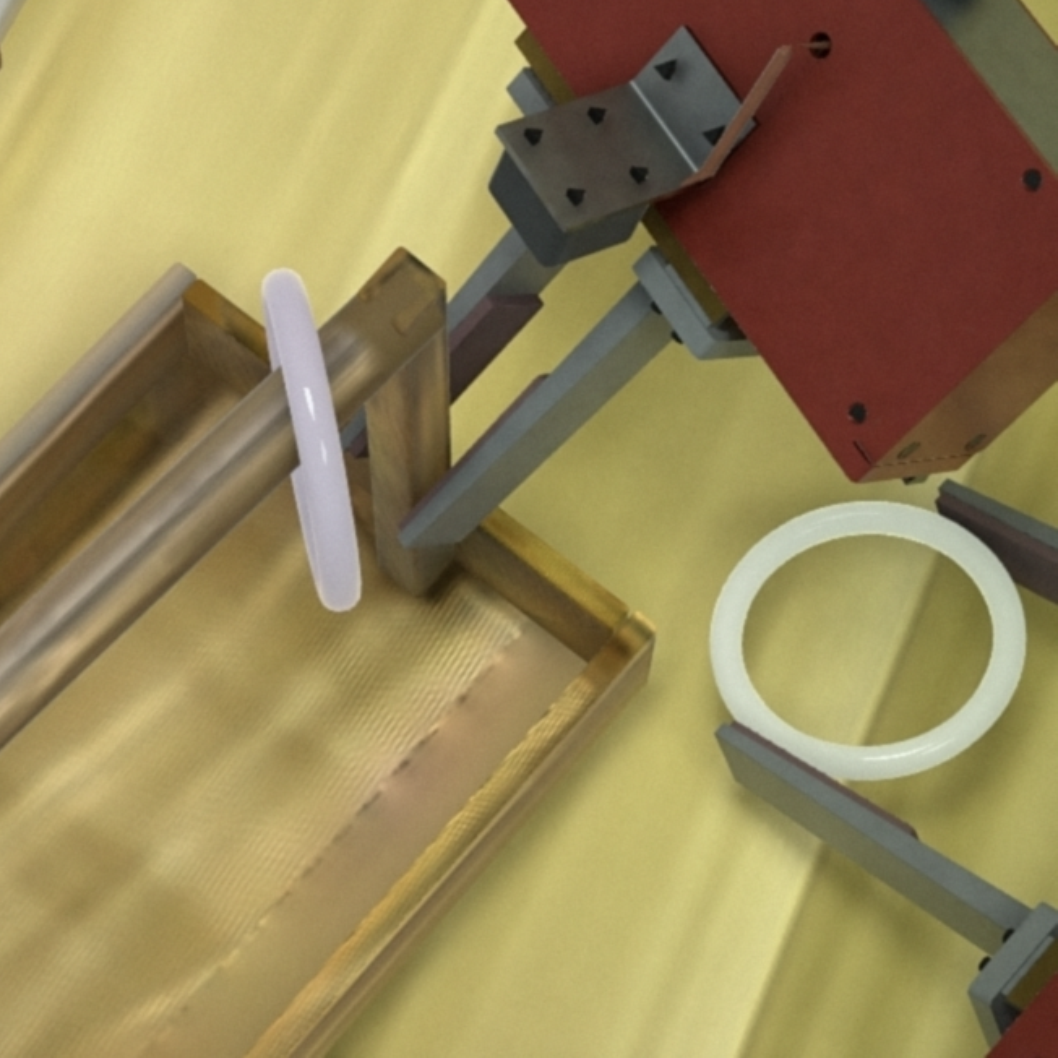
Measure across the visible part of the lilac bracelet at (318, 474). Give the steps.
Physical size ≈ 7.0 cm
Edges: (281, 269), (343, 609)
Apparent size = √((343 − 281)² + (609 − 269)²) = 346 px
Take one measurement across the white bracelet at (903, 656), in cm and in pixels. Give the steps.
Physical size ≈ 7.2 cm
Edges: (741, 559), (1000, 714)
Apparent size = √((1000 − 741)² + (714 − 559)²) = 302 px
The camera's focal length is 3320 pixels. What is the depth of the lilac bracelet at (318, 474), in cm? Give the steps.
Depth = focal length × physical size ÷ apparent size = 3320 × 7.0 ÷ 346 = 67.2 cm
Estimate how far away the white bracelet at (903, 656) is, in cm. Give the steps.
Depth = focal length × physical size ÷ apparent size = 3320 × 7.2 ÷ 302 = 79.2 cm
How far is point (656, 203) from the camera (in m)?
0.68
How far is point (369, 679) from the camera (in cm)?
79.2
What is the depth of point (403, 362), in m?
0.68
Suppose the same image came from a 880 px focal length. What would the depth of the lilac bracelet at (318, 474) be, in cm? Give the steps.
Depth = focal length × physical size ÷ apparent size = 880 × 7.0 ÷ 346 = 17.8 cm
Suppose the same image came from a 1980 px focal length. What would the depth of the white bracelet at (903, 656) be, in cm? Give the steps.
Depth = focal length × physical size ÷ apparent size = 1980 × 7.2 ÷ 302 = 47.2 cm
